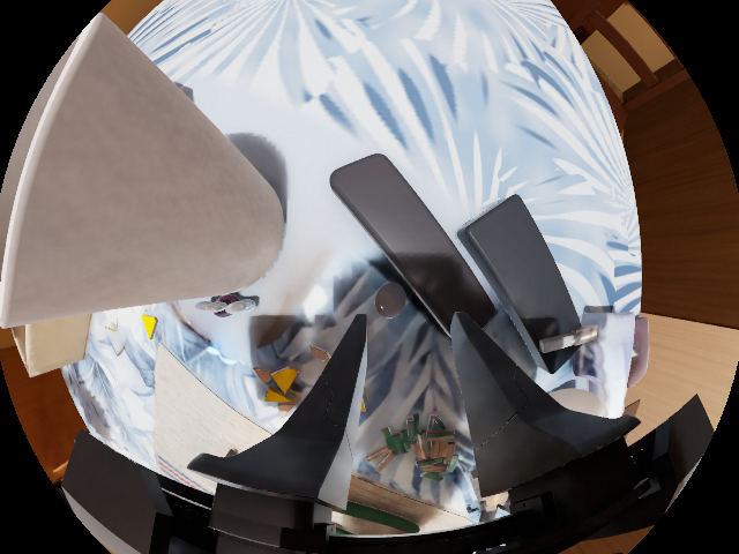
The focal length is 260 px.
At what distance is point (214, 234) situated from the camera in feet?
0.27

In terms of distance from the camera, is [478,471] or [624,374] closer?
[478,471]

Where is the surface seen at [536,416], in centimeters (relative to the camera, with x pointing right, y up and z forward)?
(4.4, -3.7, 5.3)

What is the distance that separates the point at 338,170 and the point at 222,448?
234mm

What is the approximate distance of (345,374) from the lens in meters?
0.07

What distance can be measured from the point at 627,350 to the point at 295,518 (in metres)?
0.24

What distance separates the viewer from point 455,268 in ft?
0.47

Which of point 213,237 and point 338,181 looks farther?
point 338,181

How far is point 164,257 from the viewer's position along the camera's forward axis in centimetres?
6.2

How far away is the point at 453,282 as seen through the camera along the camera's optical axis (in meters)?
0.14

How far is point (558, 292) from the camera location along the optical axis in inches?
5.62

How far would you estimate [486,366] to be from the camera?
73 mm

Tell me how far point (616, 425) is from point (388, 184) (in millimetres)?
147

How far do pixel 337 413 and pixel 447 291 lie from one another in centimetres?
10.5

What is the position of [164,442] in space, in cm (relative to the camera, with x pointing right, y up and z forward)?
(-20.0, -16.2, 16.2)

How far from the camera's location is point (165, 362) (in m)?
0.16

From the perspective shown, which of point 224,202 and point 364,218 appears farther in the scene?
point 364,218
